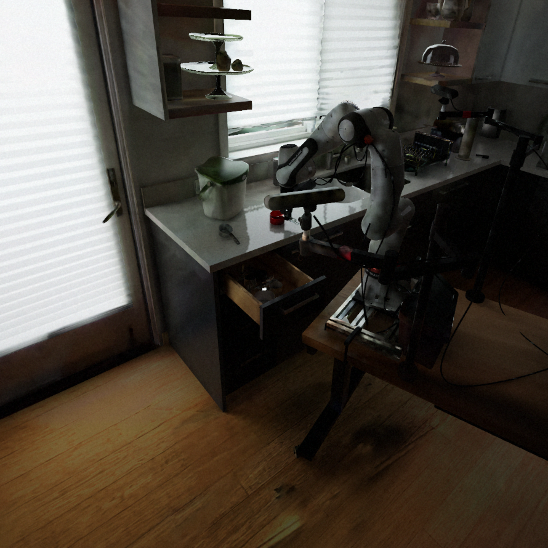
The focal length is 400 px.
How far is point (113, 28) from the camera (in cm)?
159.0
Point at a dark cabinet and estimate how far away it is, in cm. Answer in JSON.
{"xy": [237, 378], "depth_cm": 201.5}
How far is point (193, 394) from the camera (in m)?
2.135
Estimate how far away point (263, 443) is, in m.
1.920
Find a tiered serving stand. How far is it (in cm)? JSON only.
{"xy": [193, 68], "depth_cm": 169.6}
